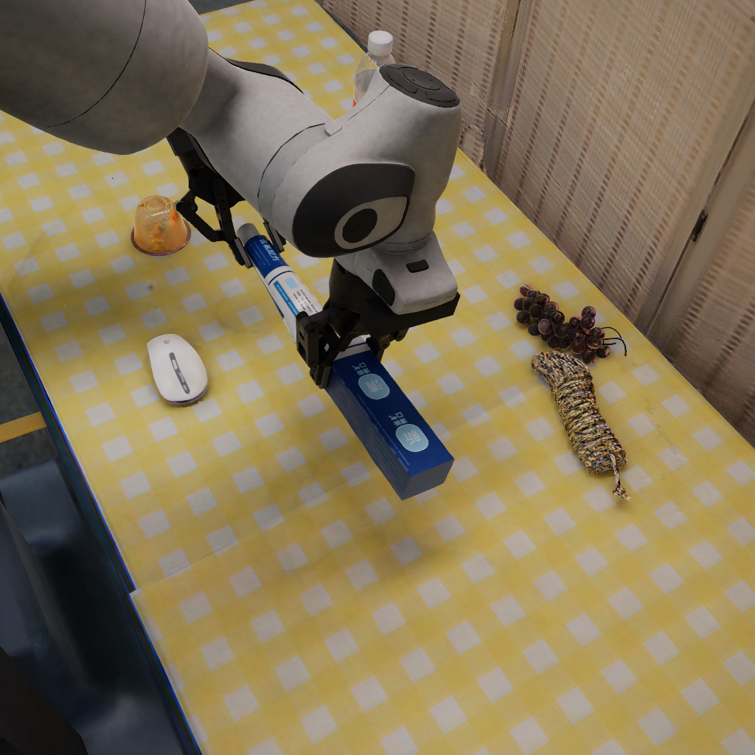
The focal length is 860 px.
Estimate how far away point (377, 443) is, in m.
0.844
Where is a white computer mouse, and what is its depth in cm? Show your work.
Location: (180, 383)
Edge pixels: (153, 376), (201, 360)
Size in pixels = √((201 - 153)² + (376 - 360)²) = 51 px
Real size ≈ 5.9 cm
Distance = focal length × real size / size in pixels = 860 × 5.9 / 51 = 99.5 cm
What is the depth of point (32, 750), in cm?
89.0
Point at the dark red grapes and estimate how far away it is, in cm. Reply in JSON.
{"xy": [579, 330], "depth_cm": 109.2}
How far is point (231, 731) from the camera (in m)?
0.799
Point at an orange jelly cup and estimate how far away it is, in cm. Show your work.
Location: (164, 239)
Edge pixels: (160, 195), (160, 255)
Size in pixels = 255 - 195 = 60 px
Real size ≈ 8.1 cm
Distance = focal length × real size / size in pixels = 860 × 8.1 / 60 = 116.1 cm
